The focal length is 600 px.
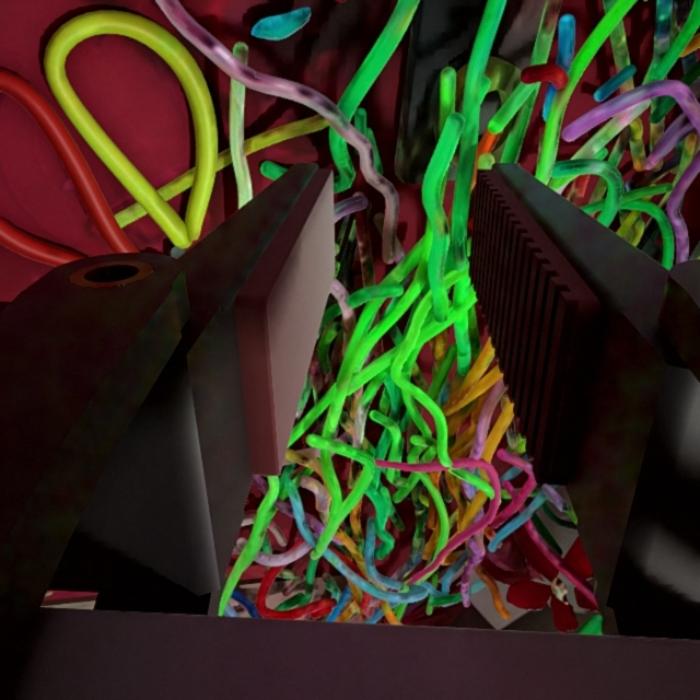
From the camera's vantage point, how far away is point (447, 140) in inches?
8.29

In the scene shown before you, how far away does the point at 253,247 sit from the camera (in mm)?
68

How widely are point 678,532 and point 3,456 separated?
0.152ft

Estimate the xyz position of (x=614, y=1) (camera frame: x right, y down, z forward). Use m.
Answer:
(0.112, -0.147, 0.256)

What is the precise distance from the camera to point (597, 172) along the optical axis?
0.818ft

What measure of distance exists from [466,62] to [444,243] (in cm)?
8.2

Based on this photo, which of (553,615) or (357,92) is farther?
(553,615)

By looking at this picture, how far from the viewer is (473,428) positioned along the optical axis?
336 mm

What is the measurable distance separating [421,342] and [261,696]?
0.265 m

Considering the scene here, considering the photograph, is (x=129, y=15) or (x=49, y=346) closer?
(x=49, y=346)

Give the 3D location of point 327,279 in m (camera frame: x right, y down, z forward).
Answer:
(-0.004, -0.013, 0.112)

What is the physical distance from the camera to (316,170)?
0.383 feet

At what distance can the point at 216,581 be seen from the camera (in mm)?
54

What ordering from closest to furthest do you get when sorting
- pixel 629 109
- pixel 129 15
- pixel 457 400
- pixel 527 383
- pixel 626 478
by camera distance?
pixel 626 478
pixel 527 383
pixel 129 15
pixel 629 109
pixel 457 400

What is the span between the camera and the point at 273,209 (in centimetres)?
8.4

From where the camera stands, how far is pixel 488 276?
0.100 m
